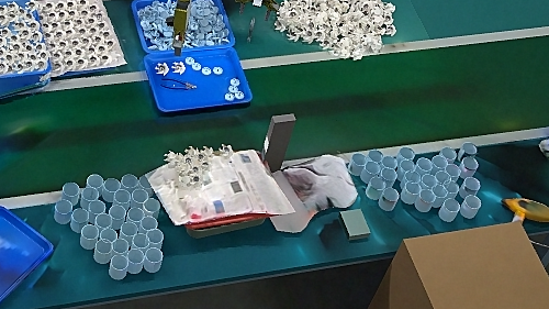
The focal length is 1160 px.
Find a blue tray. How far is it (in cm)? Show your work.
Position in the image: (198, 97)
Edges: (149, 84), (243, 73)
Apparent size = √((243 − 149)² + (84 − 73)²) = 95 px
Real size ≈ 33.7 cm
Depth = focal length × real size / apparent size = 1160 × 33.7 / 95 = 411.5 cm
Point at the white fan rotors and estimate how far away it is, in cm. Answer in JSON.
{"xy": [29, 48], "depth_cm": 391.3}
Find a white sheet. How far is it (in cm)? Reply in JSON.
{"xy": [119, 56], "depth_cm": 399.0}
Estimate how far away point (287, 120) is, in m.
3.555
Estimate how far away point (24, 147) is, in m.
3.723
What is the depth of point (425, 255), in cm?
349.9
